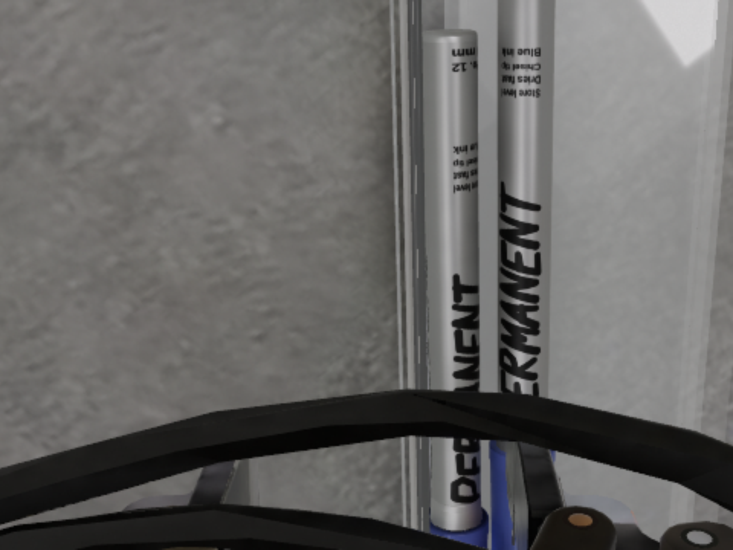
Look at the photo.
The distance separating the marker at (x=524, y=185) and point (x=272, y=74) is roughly 6.7cm.
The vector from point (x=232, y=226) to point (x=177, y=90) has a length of 3.6cm.
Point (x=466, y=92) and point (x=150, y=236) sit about 8.9cm from each other.
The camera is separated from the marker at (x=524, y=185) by 22.2cm.
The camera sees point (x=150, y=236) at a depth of 24.9cm.
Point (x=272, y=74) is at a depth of 23.6cm.
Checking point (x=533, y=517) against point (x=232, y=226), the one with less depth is point (x=533, y=517).
